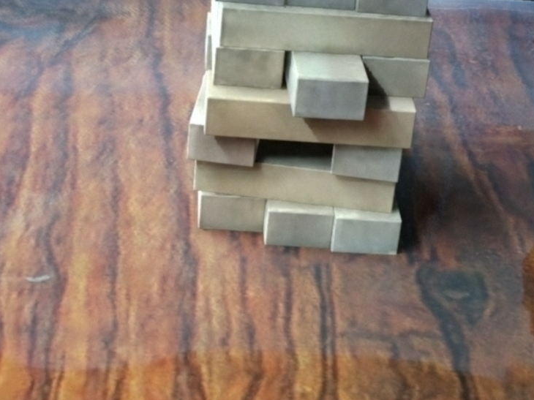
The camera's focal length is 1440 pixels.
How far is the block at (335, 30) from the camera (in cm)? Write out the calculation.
Physical span ~ 7.5 cm
Endpoints: (218, 27), (431, 33)
Apparent span = sqrt((431 - 218)**2 + (33 - 27)**2) = 213 px
Depth = focal length * physical span / apparent span = 1440 * 7.5 / 213 = 50.7 cm
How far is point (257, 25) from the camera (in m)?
0.503
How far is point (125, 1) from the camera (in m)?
0.727
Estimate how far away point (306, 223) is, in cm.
53.3
